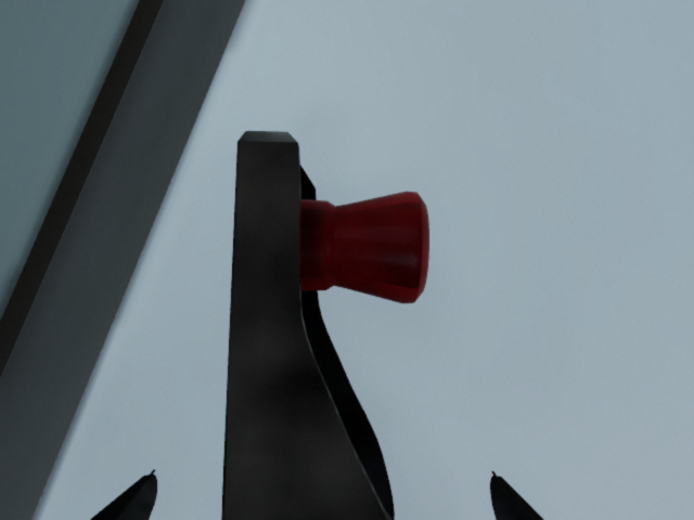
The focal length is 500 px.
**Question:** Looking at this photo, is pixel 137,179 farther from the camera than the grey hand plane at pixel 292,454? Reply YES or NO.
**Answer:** YES

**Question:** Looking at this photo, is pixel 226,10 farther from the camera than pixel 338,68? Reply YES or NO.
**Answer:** YES

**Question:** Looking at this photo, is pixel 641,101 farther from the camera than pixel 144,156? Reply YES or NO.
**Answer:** NO

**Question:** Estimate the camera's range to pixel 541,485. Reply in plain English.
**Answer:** I'd estimate 14.9 cm.

